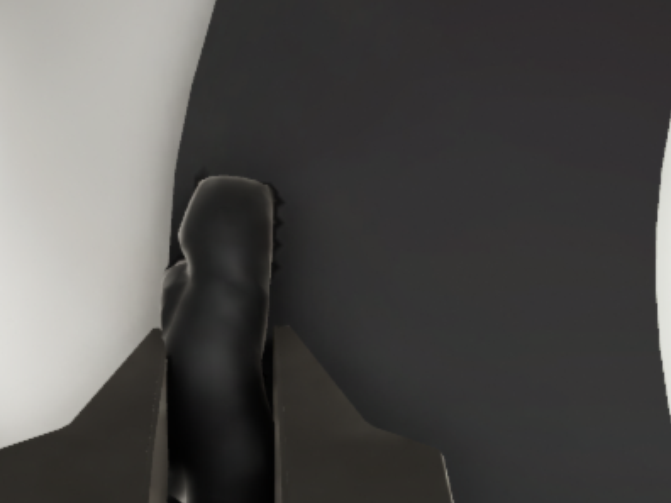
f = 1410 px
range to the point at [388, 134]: 15.2 centimeters
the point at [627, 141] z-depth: 15.3 centimeters
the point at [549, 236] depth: 15.0 centimeters
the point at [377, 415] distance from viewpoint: 14.4 centimeters
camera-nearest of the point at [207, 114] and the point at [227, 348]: the point at [227, 348]
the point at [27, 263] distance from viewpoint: 15.1 centimeters
